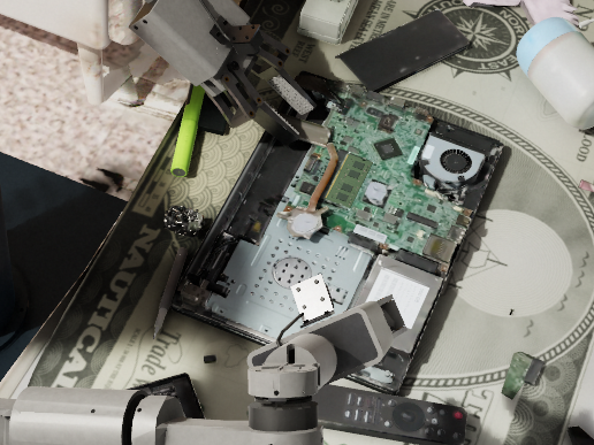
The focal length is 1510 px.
Is the separation between the green memory stick seen at (347, 188) and the camera under 3.5 m? Write 1 for yes and 0 for no. Answer: 1
Please tell me whether the black remote control seen at (378, 413) or the white power strip seen at (325, 4) is farther from the camera. Answer: The white power strip
Find the distance between the flat black panel seen at (410, 47) and the camera. Answer: 1.74 m
